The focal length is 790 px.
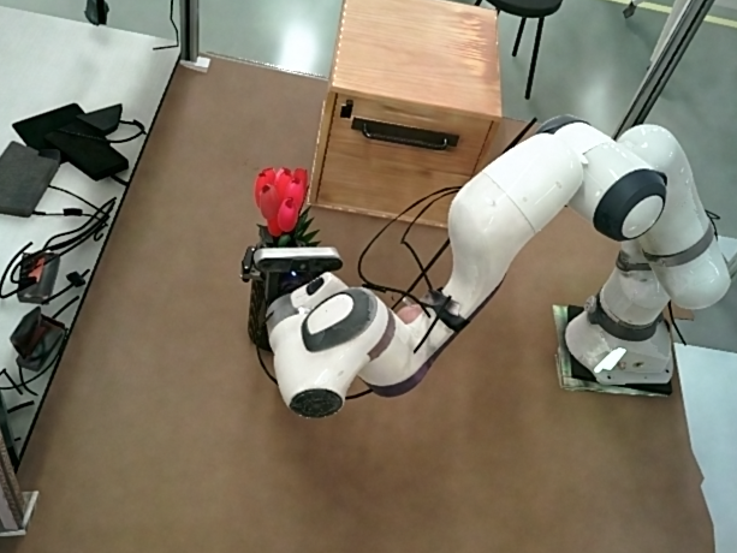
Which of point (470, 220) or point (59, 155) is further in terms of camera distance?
point (59, 155)

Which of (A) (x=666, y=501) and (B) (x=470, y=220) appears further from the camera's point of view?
(A) (x=666, y=501)

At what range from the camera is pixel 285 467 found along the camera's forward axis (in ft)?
4.45

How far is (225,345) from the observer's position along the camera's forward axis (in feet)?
4.85

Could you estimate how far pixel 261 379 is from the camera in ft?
4.75

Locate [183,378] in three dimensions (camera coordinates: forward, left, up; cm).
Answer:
(142.4, 32.9, -18.0)

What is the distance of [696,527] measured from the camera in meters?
1.41

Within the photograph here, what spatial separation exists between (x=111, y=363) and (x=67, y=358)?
0.07 metres

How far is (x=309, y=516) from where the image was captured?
4.304ft

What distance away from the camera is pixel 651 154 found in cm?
109.8

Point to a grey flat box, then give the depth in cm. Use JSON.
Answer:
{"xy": [24, 177], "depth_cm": 160.2}

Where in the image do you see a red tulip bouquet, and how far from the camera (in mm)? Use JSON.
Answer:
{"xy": [284, 215], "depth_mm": 1213}

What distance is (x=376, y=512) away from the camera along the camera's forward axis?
1.33 m

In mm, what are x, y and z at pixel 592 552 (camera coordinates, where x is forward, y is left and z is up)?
(1354, -381, -469)

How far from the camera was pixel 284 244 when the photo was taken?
1.28 meters

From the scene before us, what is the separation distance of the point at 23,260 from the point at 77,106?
469 millimetres

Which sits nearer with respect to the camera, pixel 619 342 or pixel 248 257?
pixel 248 257

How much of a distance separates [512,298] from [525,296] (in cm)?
3.2

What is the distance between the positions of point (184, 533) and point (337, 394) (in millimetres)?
426
